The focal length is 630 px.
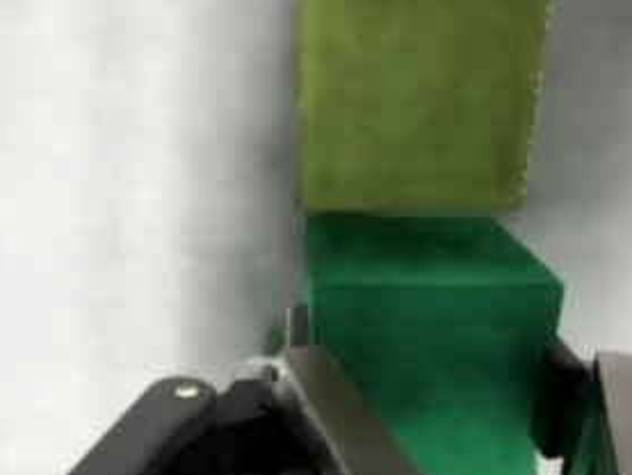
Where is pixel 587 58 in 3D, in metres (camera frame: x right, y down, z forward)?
(0.080, -0.052, 0.200)

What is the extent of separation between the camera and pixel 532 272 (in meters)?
0.14

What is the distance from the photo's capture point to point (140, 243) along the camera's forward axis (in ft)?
0.70

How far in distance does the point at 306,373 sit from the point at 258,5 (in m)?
0.13

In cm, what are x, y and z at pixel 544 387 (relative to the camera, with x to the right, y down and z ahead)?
(4.9, 3.3, 13.9)

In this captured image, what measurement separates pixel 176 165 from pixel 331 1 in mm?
85

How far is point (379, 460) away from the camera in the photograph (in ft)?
0.27

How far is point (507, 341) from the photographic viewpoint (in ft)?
0.46

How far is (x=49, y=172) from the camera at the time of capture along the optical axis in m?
0.21

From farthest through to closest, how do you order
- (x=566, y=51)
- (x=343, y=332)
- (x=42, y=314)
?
(x=42, y=314) > (x=566, y=51) > (x=343, y=332)

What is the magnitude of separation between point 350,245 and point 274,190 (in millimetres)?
57

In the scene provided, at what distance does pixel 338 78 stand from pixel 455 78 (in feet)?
0.09

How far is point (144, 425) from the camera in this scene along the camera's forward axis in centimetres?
10.4

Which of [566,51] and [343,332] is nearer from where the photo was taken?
[343,332]

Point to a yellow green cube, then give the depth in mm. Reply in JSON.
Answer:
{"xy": [382, 106], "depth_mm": 149}

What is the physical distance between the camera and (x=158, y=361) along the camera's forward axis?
0.23m

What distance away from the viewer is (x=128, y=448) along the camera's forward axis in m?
0.10

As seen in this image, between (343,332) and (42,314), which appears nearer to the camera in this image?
(343,332)
